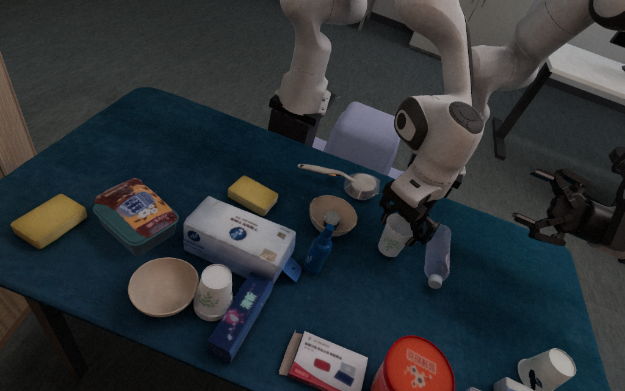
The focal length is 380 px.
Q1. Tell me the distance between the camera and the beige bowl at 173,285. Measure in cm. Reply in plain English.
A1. Around 73.5 centimeters.

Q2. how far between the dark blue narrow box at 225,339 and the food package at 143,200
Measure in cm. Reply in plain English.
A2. My estimate is 32.3 centimeters.

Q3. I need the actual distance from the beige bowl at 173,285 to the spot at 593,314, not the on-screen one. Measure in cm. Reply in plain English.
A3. About 220.2 centimeters.

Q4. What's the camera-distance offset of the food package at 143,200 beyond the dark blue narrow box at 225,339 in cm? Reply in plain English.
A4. Close to 10.7 centimeters.

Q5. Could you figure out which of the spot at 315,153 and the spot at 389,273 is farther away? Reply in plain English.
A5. It would be the spot at 315,153.

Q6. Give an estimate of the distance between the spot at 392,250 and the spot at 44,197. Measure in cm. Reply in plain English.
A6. Somewhere around 78.2 centimeters.

